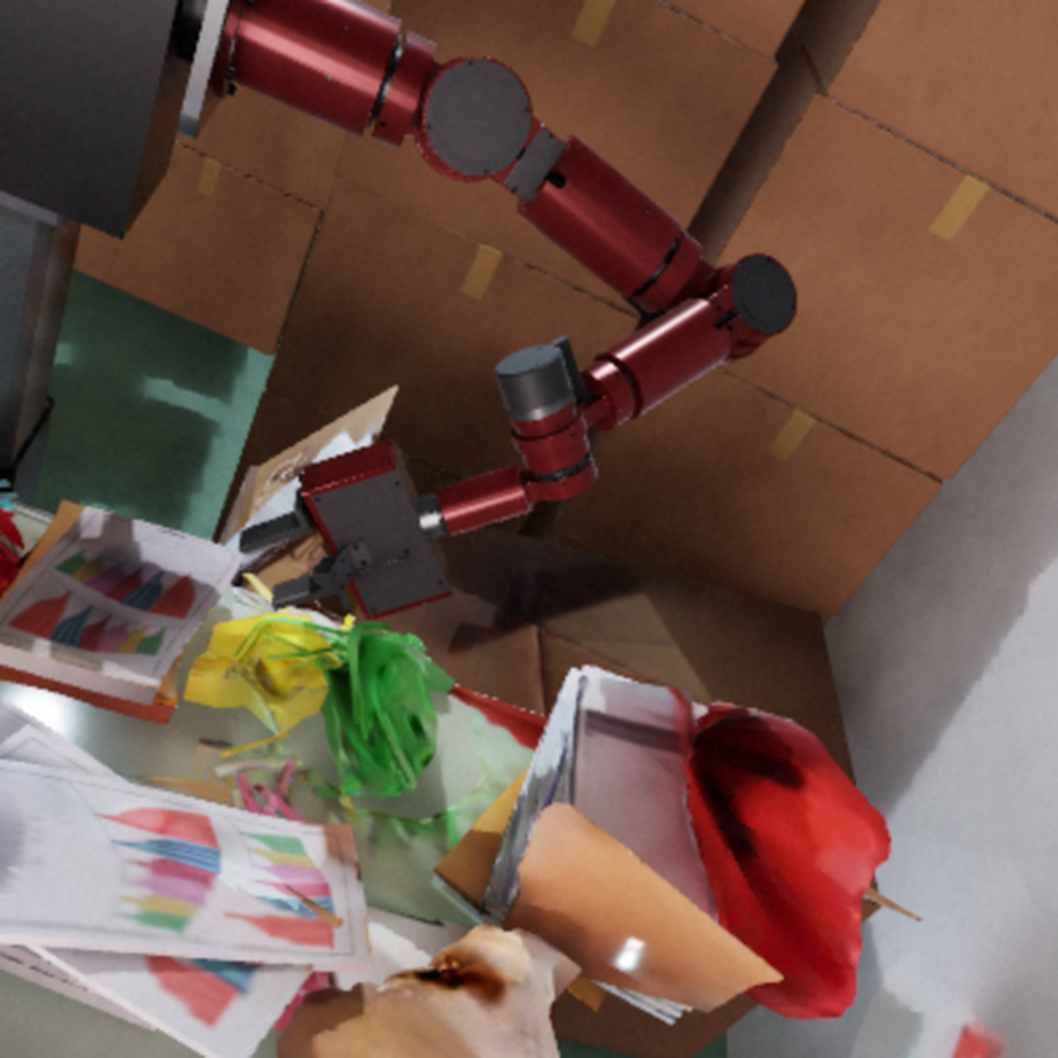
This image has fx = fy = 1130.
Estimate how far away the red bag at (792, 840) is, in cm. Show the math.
Actual span: about 30.4 cm
Edge pixels: (753, 708), (843, 1011)
Span in pixels = sqrt((843 - 753)^2 + (1011 - 708)^2) = 316 px
Distance = focal length * actual span / span in pixels = 1130 * 30.4 / 316 = 108.7 cm
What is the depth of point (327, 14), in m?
0.991
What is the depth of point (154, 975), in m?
0.761
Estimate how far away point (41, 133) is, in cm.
100.8
